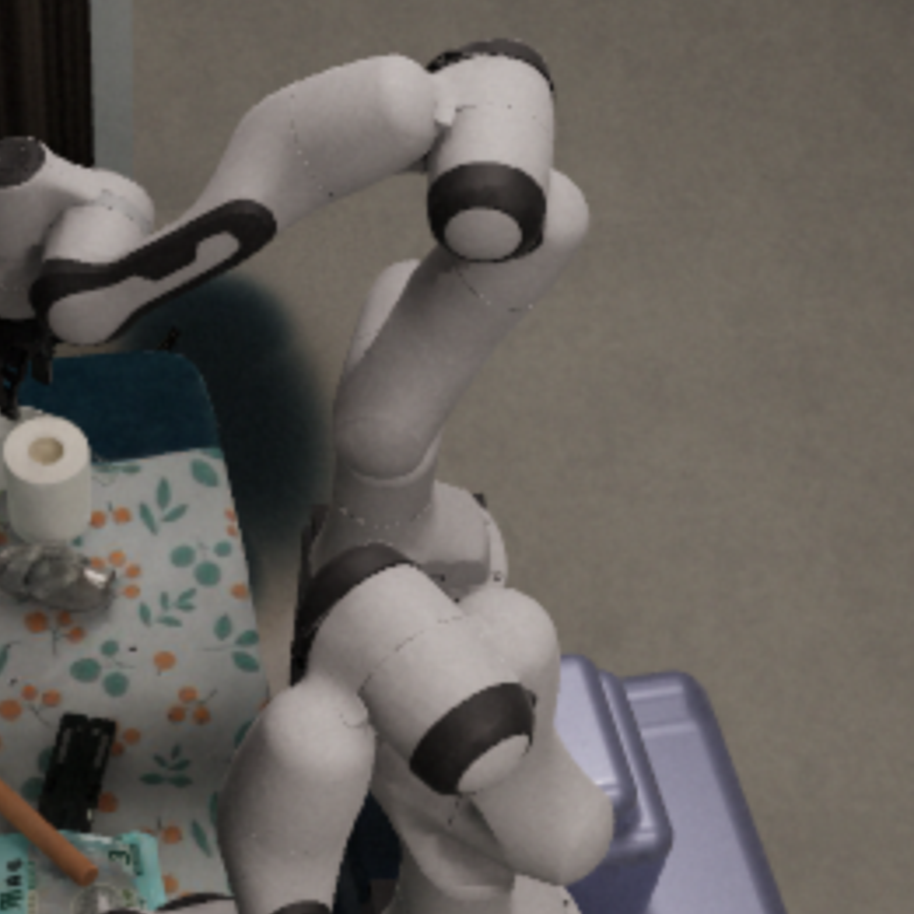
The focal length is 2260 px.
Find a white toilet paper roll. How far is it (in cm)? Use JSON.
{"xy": [8, 464], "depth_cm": 254.2}
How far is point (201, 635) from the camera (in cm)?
256.2
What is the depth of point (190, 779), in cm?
246.1
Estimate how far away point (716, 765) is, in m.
2.887
